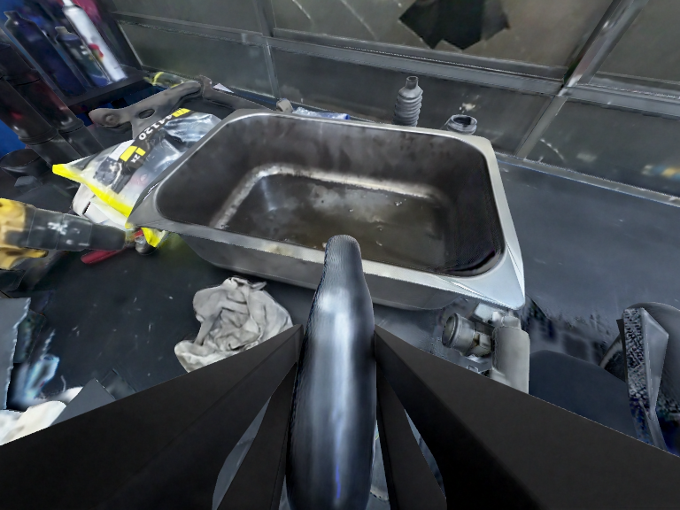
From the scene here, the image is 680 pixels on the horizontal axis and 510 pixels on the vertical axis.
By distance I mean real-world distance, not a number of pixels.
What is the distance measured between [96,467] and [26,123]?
762 mm

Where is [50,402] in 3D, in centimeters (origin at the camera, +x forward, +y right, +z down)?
(26.2, -32.9, 16.7)

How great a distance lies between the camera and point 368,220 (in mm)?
472

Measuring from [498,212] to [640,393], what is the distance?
0.213m

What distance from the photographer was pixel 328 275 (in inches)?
3.24

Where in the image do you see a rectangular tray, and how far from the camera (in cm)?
[467, 238], 36.2 cm

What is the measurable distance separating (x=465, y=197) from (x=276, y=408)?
17.49 inches

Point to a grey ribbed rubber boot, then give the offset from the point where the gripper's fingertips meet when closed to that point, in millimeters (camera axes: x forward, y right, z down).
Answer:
(407, 99), offset (345, 130, -328)

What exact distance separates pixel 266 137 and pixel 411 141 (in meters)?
0.302

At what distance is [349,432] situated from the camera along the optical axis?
0.062 metres

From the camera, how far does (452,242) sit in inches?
16.39

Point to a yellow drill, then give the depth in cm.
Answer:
(28,225), 30.2 cm

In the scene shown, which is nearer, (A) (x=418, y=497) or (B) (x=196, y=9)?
(A) (x=418, y=497)

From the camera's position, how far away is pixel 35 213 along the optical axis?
0.311m

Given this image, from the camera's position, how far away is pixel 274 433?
0.064m

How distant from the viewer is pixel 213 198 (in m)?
0.437

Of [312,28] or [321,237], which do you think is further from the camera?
[312,28]

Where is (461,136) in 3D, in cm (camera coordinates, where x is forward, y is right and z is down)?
(41.2, 21.8, -21.1)

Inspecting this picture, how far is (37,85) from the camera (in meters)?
0.450

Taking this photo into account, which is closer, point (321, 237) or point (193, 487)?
point (193, 487)
